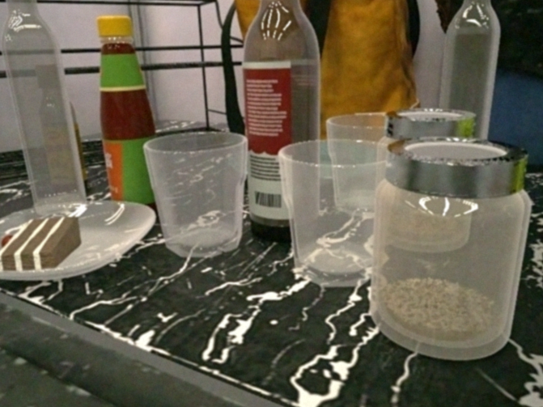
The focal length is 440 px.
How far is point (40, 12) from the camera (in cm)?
86.7
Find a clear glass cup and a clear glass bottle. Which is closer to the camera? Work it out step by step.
Clear glass cup: pixel (192, 214), depth ≈ 34.0 cm
Clear glass bottle: pixel (46, 169), depth ≈ 44.8 cm
Depths: 34.0 < 44.8
Answer: clear glass cup
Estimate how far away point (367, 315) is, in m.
0.272
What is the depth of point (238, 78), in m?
0.994
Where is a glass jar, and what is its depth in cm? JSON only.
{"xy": [460, 298], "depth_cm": 21.6}
